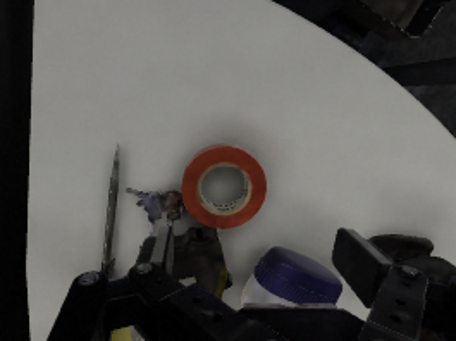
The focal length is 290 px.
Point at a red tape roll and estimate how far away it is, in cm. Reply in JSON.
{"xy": [222, 216], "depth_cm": 23.3}
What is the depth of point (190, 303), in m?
0.085
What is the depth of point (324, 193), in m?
0.249
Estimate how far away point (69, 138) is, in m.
0.230
